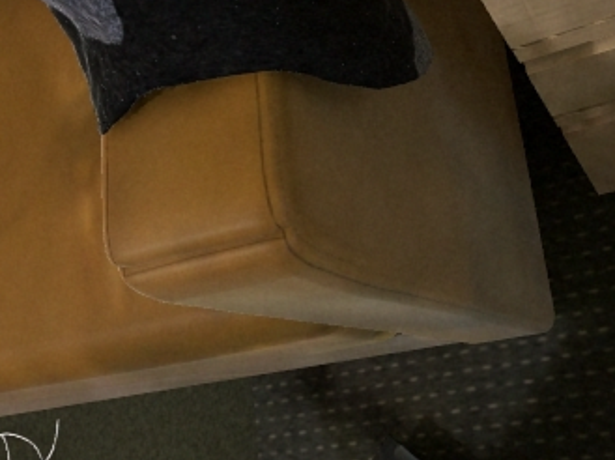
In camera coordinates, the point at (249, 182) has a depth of three hundred nine millimetres.
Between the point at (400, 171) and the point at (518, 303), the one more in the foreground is the point at (400, 171).
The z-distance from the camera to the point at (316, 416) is one thousand forty-two millimetres.
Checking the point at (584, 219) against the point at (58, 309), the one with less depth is the point at (58, 309).
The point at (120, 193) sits three hundred forty-five millimetres from the camera.
